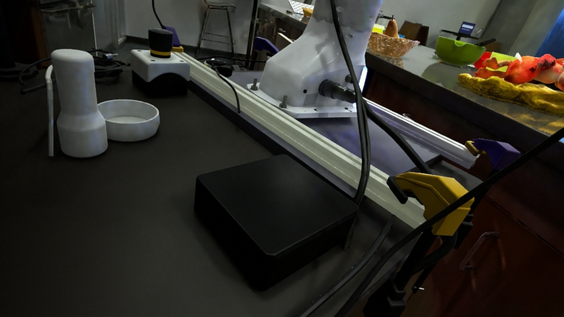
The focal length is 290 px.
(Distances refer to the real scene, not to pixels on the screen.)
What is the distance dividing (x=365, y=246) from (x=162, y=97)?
413 mm

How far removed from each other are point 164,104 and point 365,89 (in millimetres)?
737

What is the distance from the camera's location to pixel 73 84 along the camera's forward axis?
0.916 feet

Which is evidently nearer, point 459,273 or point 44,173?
point 44,173

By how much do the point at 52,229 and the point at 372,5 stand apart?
0.50m

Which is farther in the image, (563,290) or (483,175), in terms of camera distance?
(483,175)

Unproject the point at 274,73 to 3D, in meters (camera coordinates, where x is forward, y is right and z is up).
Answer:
(0.477, -0.012, 0.140)

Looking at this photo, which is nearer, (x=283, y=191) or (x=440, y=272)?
(x=283, y=191)

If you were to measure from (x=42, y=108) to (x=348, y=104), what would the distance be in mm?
466

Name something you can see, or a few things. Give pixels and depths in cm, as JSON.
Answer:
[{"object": "small white bottle", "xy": [76, 99], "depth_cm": 28.7}, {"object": "small white dish", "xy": [141, 114], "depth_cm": 41.3}, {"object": "small computer", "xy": [282, 200], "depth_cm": 26.0}, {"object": "stop button", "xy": [151, 70], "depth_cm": 46.6}, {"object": "yellow knitted cloth", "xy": [542, 102], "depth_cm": 63.5}, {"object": "large green bowl", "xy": [451, 55], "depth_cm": 115.6}]

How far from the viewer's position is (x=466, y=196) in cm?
19.1

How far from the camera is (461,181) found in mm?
468

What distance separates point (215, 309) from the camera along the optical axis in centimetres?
20.3

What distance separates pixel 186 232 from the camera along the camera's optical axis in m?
0.26

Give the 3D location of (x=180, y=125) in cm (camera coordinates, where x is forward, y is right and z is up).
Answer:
(42.9, -15.0, 4.9)

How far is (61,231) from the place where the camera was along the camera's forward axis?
23.1 cm

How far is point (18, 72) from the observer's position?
443mm

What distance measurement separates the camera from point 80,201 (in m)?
0.26
